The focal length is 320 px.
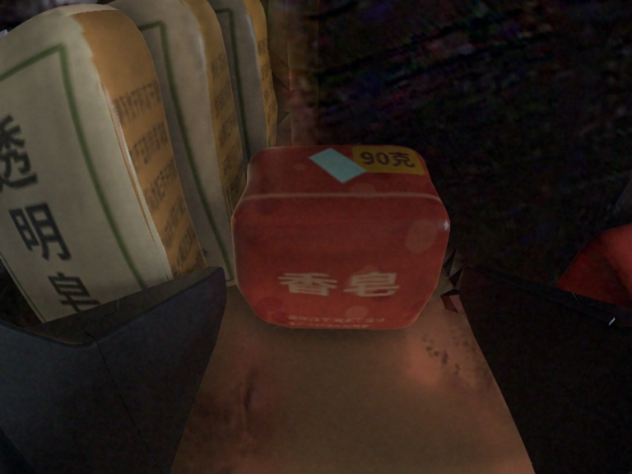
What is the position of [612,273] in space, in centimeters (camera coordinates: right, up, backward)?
(8.8, -1.1, -6.5)

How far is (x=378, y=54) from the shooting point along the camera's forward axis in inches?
4.60

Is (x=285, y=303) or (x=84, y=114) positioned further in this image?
(x=285, y=303)

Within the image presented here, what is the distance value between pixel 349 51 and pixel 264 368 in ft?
0.443

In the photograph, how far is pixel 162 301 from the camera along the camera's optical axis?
0.054m

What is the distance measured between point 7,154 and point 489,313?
0.123 meters

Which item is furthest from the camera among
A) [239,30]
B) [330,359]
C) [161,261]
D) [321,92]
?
[321,92]

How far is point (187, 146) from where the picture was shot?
3.28 inches

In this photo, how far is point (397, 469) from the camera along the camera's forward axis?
0.083 meters

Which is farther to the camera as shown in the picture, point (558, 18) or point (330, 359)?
point (330, 359)

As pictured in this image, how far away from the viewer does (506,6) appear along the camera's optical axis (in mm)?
72

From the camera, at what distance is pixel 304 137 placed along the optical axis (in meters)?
0.155

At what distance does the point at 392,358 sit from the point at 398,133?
0.095 metres

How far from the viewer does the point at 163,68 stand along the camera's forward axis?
6.7 cm

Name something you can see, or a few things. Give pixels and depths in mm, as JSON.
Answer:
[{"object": "red packet", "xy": [350, 230], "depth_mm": 84}]

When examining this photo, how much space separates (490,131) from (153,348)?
0.412 ft

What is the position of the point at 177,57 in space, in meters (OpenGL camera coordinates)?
(-0.035, 0.045, -0.066)

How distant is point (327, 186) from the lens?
9.3 cm
